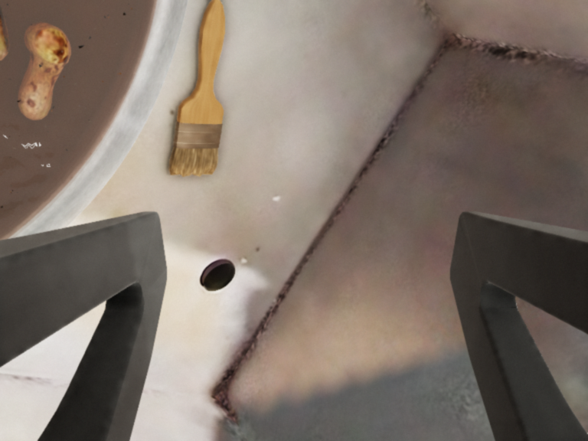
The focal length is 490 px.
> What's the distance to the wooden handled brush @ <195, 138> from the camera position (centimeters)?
about 50.7 cm
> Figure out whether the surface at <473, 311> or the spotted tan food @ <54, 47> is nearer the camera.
the surface at <473, 311>
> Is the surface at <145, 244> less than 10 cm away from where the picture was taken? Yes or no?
yes
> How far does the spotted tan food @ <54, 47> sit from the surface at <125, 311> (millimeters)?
about 267 mm
